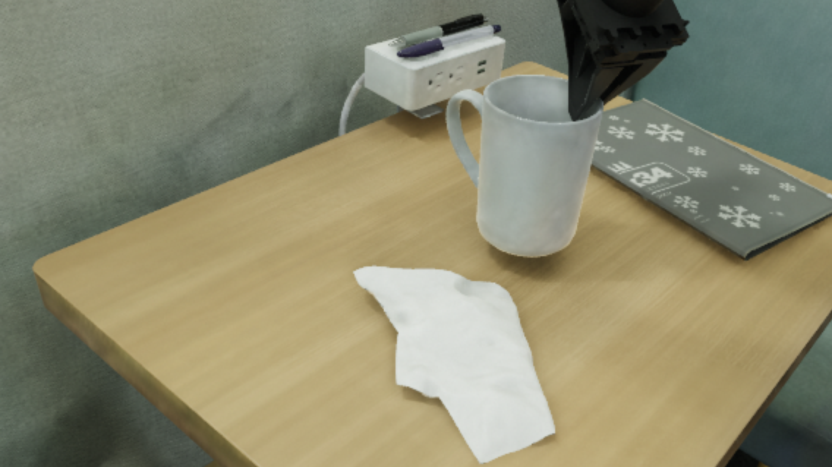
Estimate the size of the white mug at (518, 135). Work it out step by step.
Real size ~ 13.8 cm
Edges: (494, 245), (532, 75)
Size in pixels = sqrt((532 - 494)**2 + (245 - 75)**2) = 174 px
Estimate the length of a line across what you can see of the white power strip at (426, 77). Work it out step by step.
Real size ~ 15.0 cm
Edges: (364, 80), (500, 74)
Size in pixels = sqrt((500 - 364)**2 + (80 - 74)**2) = 136 px
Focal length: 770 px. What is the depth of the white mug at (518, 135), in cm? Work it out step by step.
Depth = focal length * real size / size in pixels = 770 * 13.8 / 174 = 61.1 cm
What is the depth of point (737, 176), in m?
0.785
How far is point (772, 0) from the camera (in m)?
1.231
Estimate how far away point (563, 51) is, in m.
1.232
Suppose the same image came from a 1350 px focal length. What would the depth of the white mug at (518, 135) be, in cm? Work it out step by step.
Depth = focal length * real size / size in pixels = 1350 * 13.8 / 174 = 107.1 cm
